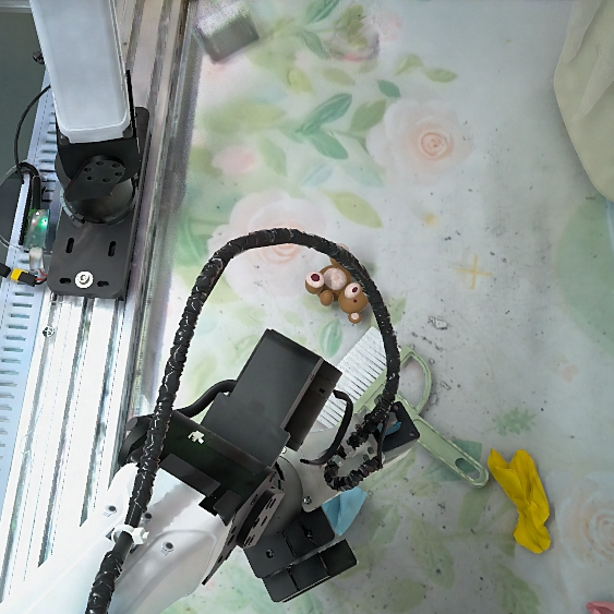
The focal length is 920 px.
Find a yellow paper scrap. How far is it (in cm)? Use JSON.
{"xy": [521, 493], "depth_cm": 73.9}
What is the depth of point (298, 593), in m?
0.66
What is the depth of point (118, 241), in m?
0.85
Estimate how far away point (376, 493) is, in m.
0.76
